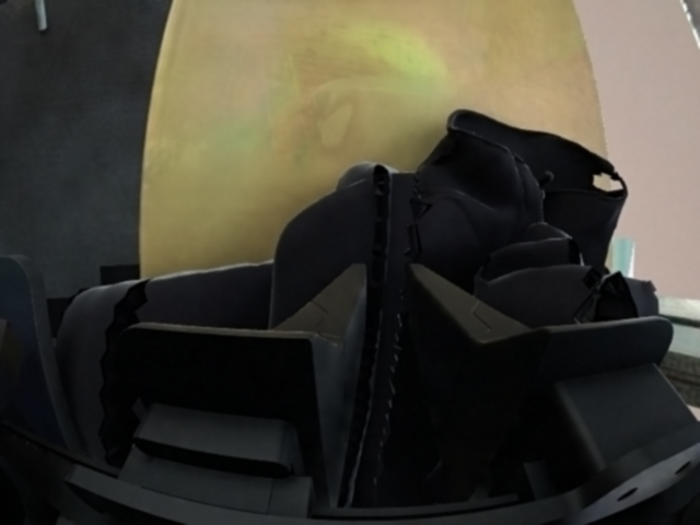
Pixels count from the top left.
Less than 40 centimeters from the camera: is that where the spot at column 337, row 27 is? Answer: yes
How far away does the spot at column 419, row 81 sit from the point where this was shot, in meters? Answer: 0.229 meters
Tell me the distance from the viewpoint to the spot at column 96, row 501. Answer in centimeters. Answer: 2.8 centimeters
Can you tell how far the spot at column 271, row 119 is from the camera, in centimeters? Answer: 20.0 centimeters
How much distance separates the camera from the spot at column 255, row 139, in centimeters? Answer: 19.7 centimeters
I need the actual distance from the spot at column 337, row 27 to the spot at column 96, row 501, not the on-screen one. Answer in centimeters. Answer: 27.1 centimeters
